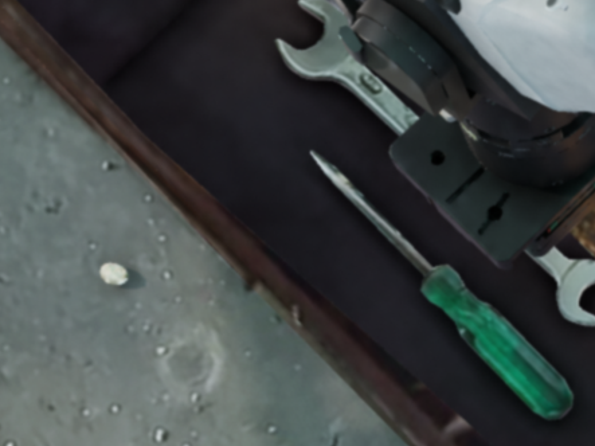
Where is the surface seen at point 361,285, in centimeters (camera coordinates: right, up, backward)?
(2.9, -2.8, -101.9)

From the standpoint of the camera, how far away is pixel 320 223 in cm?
102.9

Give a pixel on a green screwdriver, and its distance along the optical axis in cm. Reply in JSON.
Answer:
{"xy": [493, 331], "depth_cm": 98.1}

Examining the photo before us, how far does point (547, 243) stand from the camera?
32.74 inches

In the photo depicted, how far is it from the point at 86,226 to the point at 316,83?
24.8 cm

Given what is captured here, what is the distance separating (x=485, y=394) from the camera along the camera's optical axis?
997 millimetres

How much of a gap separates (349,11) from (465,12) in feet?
0.320

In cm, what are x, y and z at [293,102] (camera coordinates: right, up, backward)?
(-0.2, 5.6, -104.6)

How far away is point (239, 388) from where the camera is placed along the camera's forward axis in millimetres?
797

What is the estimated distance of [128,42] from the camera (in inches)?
41.31

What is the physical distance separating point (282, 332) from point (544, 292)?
23.4cm

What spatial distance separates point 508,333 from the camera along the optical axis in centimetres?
98.2

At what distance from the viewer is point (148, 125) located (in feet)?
3.463

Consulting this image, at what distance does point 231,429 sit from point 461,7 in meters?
0.222

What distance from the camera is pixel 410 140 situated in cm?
83.5
